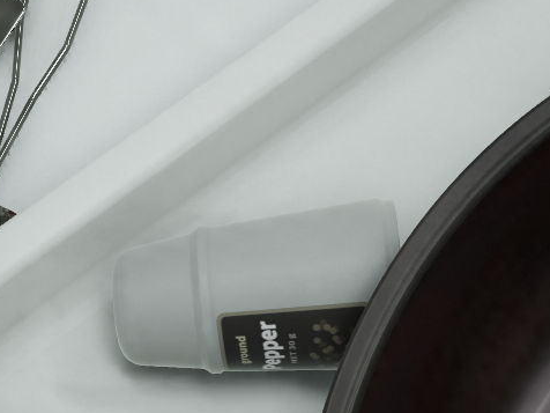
How far does the point at (9, 362) lie from the point of view of this shot in inches? Number only.
22.2
How far into the scene is the point at (24, 294), counting from the camera in inches? Number only.
21.9
Please compute the straight-line distance between the grey shaker at (276, 310) and the point at (9, 362). Use inches. Number only.
3.0
